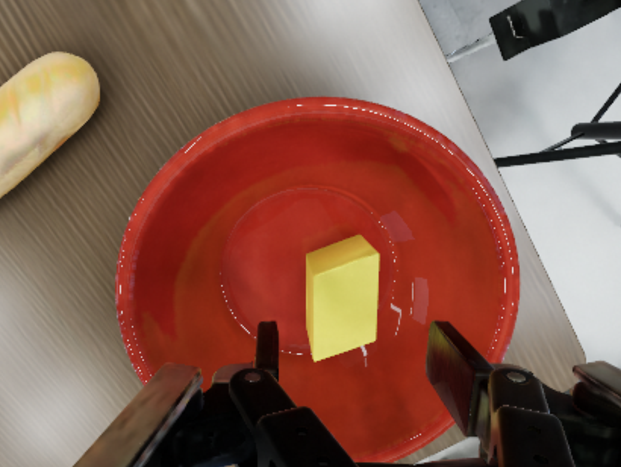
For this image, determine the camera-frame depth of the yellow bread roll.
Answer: 189 millimetres.
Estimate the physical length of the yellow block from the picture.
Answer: 53 millimetres.
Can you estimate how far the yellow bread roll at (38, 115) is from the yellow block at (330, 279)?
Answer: 140 millimetres.
